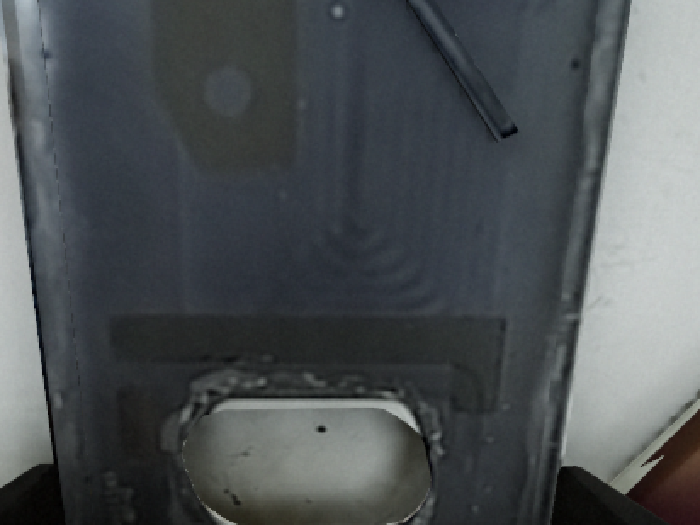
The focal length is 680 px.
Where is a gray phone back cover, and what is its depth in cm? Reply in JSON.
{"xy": [315, 231], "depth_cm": 9.5}
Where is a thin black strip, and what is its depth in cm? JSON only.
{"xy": [427, 16], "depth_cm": 8.5}
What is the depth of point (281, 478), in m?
0.13
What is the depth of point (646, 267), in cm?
12.0
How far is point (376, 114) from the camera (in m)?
0.09
